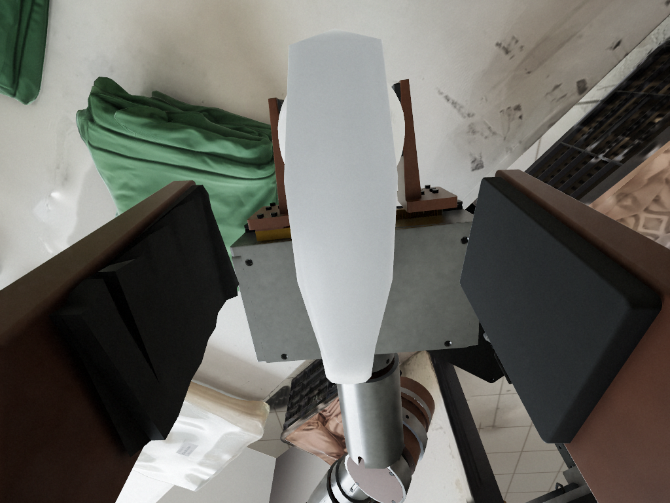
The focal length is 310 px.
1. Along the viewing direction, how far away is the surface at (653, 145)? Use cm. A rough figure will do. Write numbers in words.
seventy-four centimetres
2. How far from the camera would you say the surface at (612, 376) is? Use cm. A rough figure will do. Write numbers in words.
three centimetres
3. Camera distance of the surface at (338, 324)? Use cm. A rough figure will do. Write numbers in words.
seven centimetres
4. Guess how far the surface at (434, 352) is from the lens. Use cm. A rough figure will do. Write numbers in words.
one hundred one centimetres
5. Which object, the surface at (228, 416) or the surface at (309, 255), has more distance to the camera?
the surface at (228, 416)
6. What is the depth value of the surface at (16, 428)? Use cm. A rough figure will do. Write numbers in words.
three centimetres
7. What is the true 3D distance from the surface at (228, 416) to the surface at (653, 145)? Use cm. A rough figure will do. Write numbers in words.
one hundred eight centimetres
